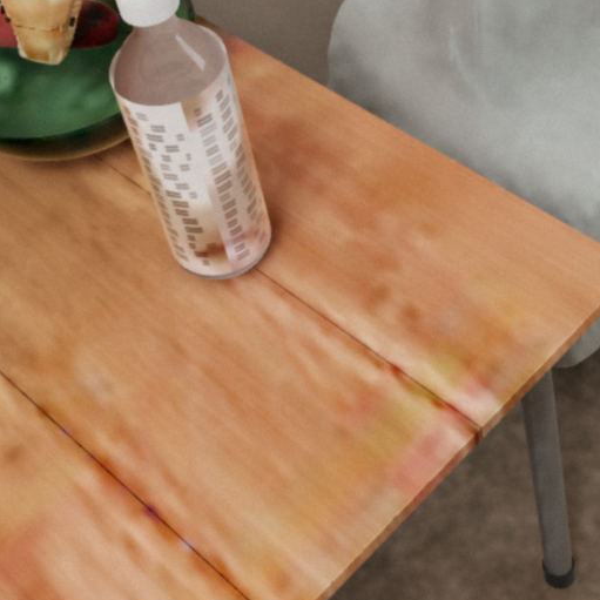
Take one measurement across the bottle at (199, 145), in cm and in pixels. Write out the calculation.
True size ≈ 6.4 cm
Endpoints: (141, 165), (246, 130)
Size in the image = √((246 - 141)² + (165 - 130)²) = 111 px
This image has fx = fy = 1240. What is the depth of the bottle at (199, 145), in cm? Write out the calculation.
Depth = focal length × true size / size in the image = 1240 × 6.4 / 111 = 71.5 cm
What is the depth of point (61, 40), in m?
0.80
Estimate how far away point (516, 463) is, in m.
1.17
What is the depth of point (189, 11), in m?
0.85
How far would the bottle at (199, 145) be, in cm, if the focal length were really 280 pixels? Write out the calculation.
Depth = focal length × true size / size in the image = 280 × 6.4 / 111 = 16.1 cm
